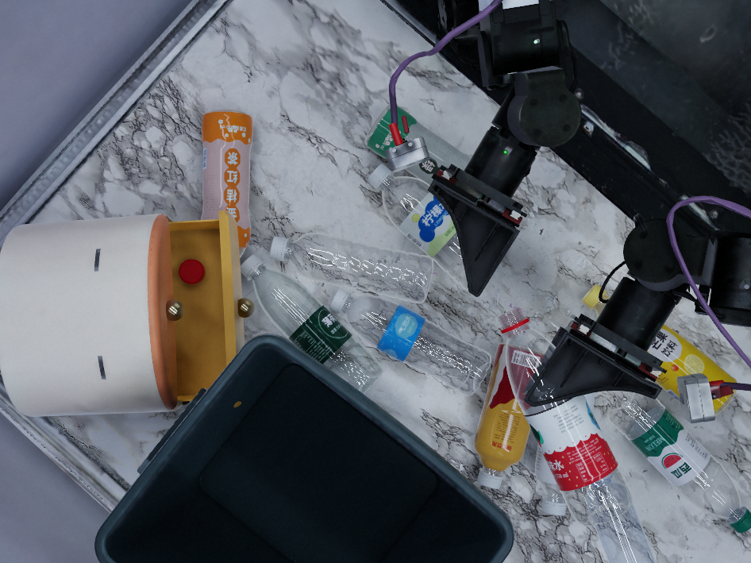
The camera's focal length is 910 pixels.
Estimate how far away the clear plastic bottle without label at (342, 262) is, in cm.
116.9
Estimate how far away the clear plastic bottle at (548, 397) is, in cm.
87.5
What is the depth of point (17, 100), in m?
1.06
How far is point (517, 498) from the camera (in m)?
1.19
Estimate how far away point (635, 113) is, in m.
1.22
